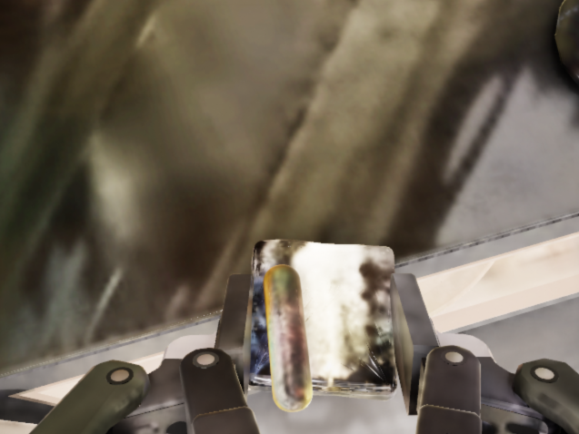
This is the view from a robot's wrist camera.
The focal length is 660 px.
| the point at (382, 25) observed depth | 26 centimeters |
| foreground pick, the point at (544, 380) vs the point at (450, 120) | the point at (544, 380) |
| the point at (314, 313) vs the point at (223, 124) nearer | the point at (314, 313) |
| the point at (53, 151) observed depth | 24 centimeters |
| the point at (245, 10) camera distance | 26 centimeters |
